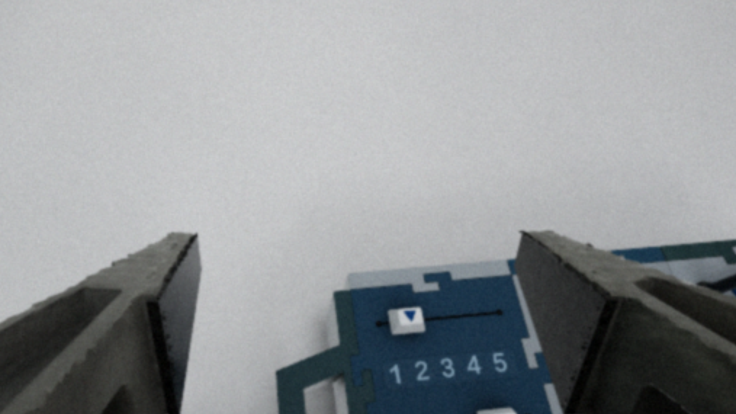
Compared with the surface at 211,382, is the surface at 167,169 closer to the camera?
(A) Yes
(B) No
(B) No
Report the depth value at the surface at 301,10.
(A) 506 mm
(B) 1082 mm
(A) 506 mm
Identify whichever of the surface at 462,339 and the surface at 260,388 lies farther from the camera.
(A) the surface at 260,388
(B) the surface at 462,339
(A) the surface at 260,388
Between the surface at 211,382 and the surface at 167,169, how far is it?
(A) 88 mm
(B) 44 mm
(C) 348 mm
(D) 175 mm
(D) 175 mm
